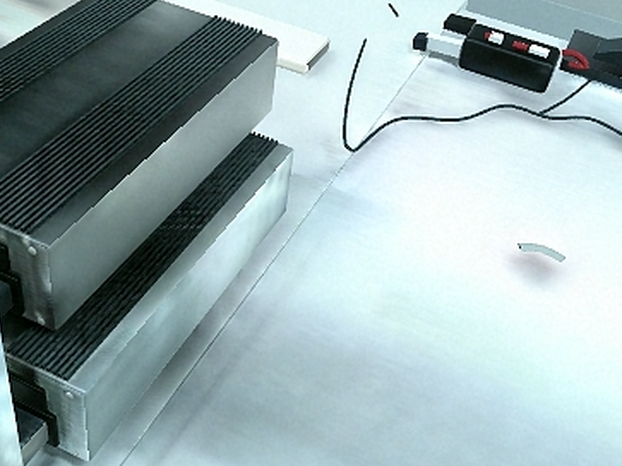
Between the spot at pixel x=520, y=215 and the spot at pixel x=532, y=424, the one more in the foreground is the spot at pixel x=532, y=424.
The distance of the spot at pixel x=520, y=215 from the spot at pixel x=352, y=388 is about two hundred fourteen millimetres.
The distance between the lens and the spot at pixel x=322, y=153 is six hundred fifty-five millimetres.
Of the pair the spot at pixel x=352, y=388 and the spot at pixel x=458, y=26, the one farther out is the spot at pixel x=458, y=26.
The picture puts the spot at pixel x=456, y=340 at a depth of five hundred twenty-six millimetres.
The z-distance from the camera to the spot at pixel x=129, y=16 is five hundred twenty-one millimetres.
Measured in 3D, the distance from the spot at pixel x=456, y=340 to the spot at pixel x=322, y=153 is one hundred ninety-seven millimetres.
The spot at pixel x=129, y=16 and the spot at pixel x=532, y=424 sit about three hundred thirty-nine millimetres from each other.
